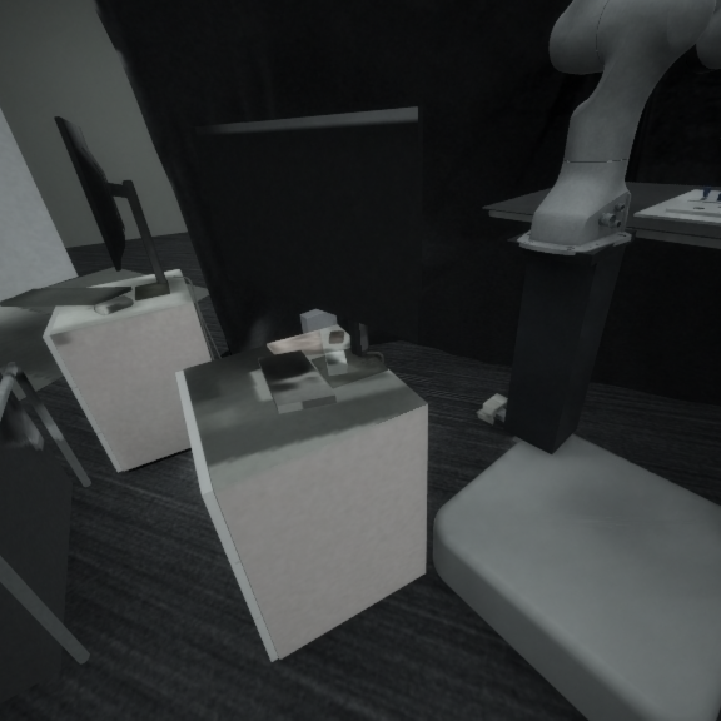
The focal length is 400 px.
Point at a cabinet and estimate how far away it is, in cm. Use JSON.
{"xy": [326, 491], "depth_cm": 68.8}
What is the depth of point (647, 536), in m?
0.81
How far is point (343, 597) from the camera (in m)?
0.86
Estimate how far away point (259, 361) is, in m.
0.85
